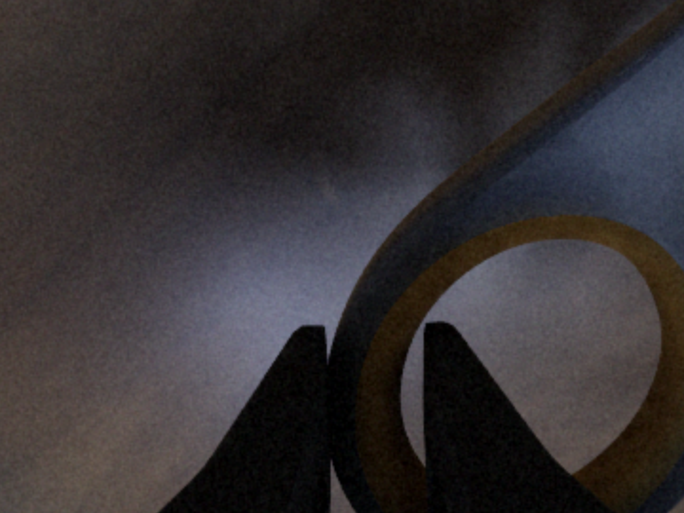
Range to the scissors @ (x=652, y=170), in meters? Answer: Roughly 0.092 meters from the viewpoint.
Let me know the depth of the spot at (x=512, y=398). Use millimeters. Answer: The depth is 173 millimeters.
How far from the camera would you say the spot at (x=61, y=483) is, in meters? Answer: It's 0.188 meters away.
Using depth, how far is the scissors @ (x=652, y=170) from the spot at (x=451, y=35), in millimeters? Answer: Just about 62 millimeters.
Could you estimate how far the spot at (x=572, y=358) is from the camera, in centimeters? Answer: Roughly 16.9 centimeters.
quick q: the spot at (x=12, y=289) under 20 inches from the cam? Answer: Yes.
